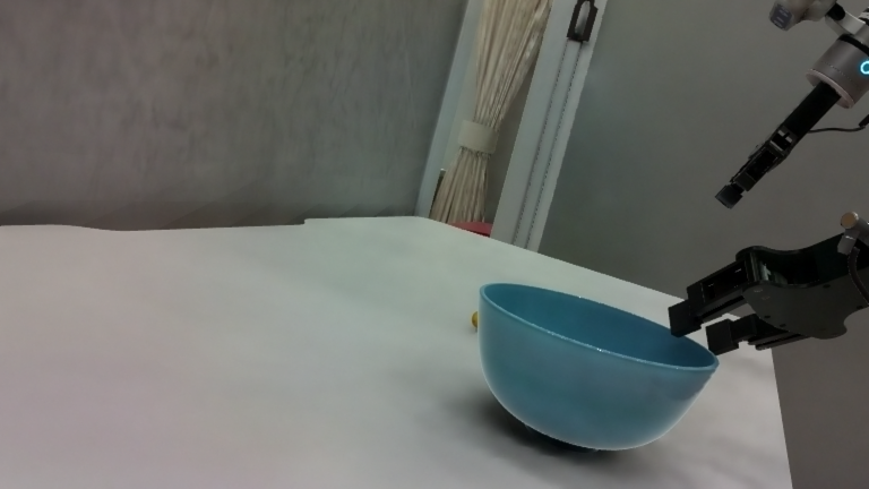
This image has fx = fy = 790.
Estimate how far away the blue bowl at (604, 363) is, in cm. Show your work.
Physical size ≈ 12.2 cm
Opposite edges: (478, 341), (686, 410)
Size in the image = √((686 − 478)² + (410 − 341)²) = 219 px
Distance = focal length × physical size ÷ size in the image = 790 × 12.2 ÷ 219 = 44.0 cm
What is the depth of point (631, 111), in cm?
199.5
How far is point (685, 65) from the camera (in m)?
1.944
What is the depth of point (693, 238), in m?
1.954
